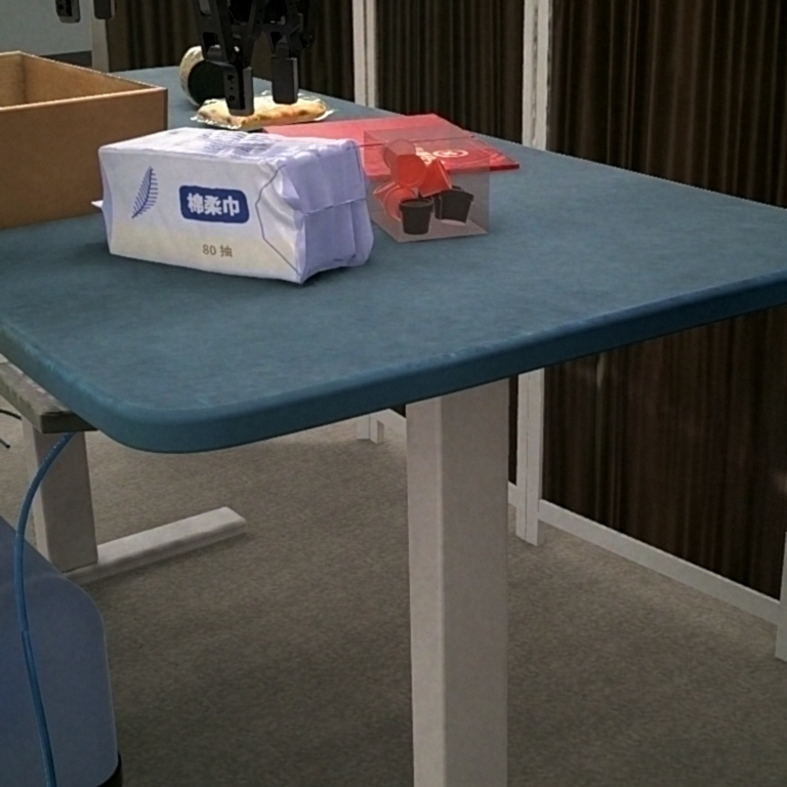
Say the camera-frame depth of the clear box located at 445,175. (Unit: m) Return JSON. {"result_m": 1.245}
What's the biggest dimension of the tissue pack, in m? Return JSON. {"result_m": 0.234}
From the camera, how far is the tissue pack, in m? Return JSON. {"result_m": 1.138}
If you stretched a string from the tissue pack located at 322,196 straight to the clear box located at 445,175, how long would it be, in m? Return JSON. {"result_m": 0.151}
